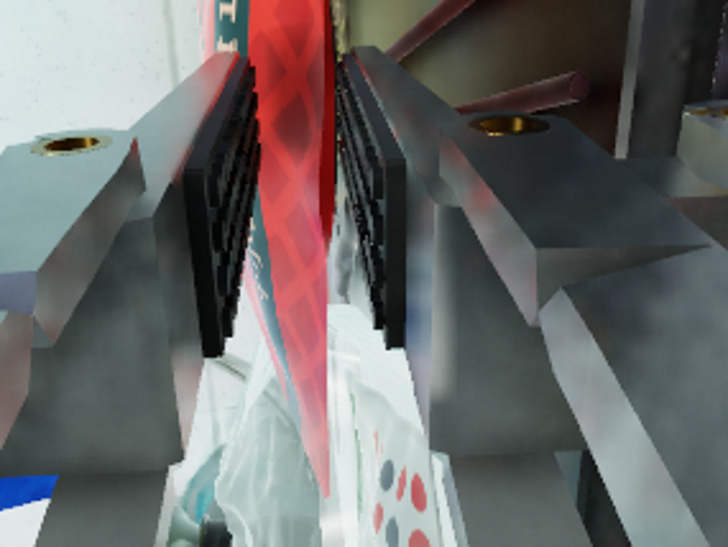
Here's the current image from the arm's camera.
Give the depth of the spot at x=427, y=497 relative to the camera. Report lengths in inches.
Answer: 9.6 in, roughly.
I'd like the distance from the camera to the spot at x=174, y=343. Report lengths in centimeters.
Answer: Maybe 5.8 cm.
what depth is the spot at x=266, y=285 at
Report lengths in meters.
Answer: 0.167 m or so.
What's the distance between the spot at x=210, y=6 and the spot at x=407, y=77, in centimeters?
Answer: Best guess: 7.4 cm.
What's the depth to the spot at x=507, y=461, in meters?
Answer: About 0.062 m from the camera.
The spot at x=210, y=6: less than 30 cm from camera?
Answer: yes
